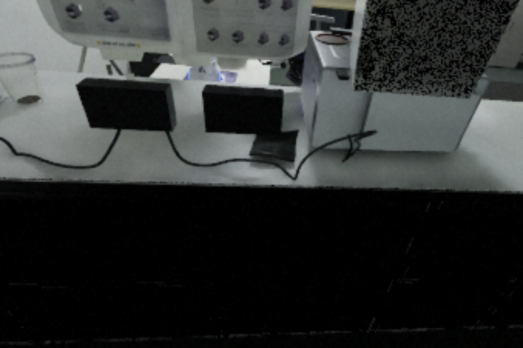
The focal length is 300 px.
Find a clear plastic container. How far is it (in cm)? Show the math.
Location: (10, 71)
Edges: (7, 52), (21, 105)
Size in pixels = √((21 - 7)² + (105 - 52)²) = 55 px
Physical size ≈ 15.5 cm
Depth = focal length × physical size / size in pixels = 300 × 15.5 / 55 = 84.5 cm
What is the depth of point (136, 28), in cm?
49.5
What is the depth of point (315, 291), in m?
1.004
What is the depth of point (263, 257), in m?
0.876
